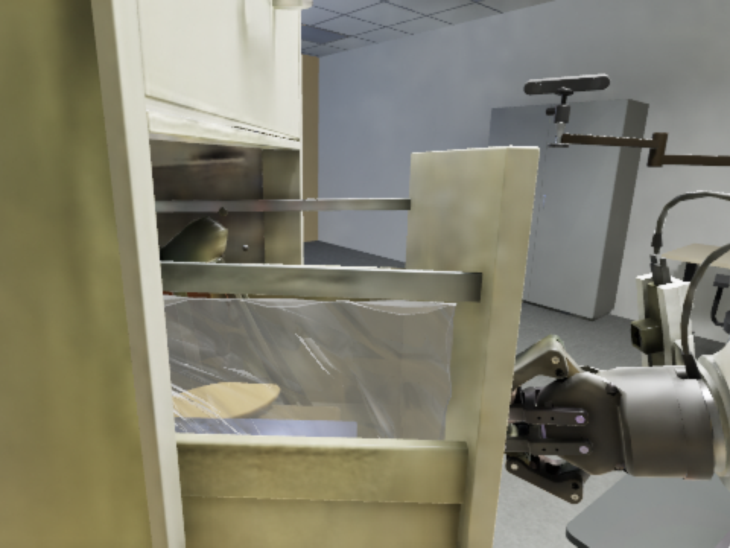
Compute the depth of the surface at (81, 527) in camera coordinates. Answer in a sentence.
From the lens, the surface at (81, 527) is about 17.3 cm away.
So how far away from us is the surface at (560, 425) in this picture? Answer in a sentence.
The distance between the lens and the surface at (560, 425) is 33.5 cm.
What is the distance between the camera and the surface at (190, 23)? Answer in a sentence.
Measured from the camera, the surface at (190, 23) is 18.6 cm away.
